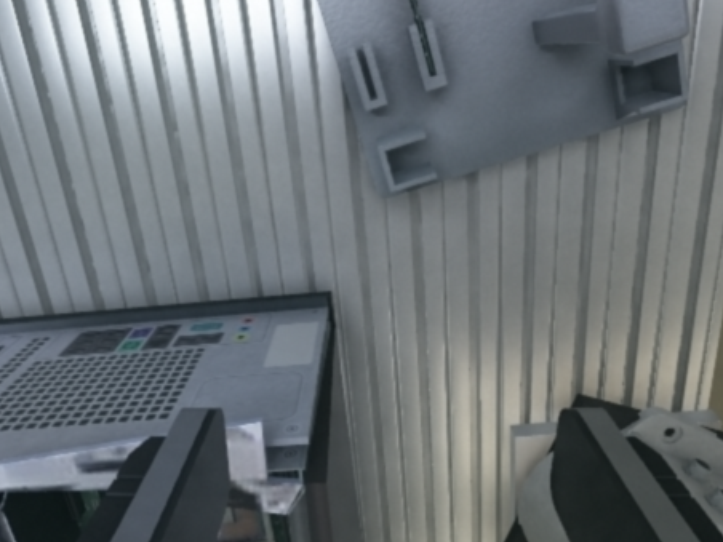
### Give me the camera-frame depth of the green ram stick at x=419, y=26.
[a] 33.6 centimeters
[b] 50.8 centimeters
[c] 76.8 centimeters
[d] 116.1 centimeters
[a] 33.6 centimeters

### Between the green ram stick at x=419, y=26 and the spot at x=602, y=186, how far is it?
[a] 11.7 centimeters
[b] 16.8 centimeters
[b] 16.8 centimeters

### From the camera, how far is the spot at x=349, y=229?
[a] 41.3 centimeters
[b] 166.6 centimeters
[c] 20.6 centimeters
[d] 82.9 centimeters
[a] 41.3 centimeters

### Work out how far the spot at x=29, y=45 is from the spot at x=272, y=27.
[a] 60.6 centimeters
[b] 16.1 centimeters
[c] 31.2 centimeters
[b] 16.1 centimeters

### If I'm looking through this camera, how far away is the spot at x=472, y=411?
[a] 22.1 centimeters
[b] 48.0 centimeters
[b] 48.0 centimeters

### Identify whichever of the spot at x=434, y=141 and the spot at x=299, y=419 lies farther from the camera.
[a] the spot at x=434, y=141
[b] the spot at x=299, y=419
[a] the spot at x=434, y=141

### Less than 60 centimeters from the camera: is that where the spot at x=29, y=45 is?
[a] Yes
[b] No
[a] Yes

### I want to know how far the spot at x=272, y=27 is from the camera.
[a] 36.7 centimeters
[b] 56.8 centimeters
[a] 36.7 centimeters

